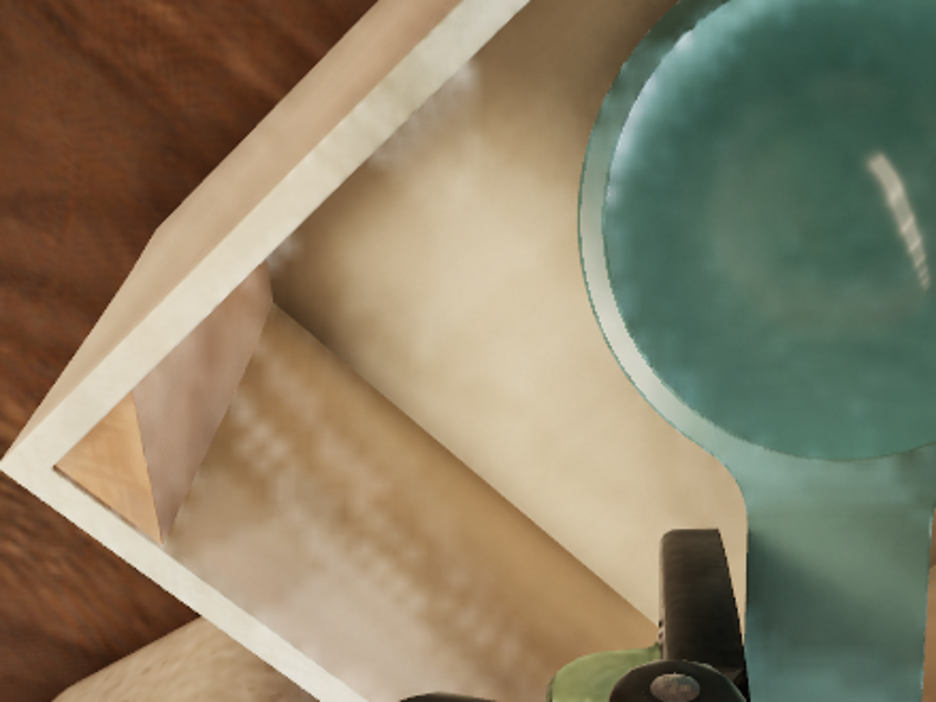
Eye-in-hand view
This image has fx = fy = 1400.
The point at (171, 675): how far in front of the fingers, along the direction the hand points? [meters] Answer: 0.046
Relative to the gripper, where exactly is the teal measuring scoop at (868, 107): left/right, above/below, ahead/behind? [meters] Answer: 0.003 to the right; 0.055 up; 0.032 forward
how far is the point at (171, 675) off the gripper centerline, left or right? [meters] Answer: 0.100 to the left
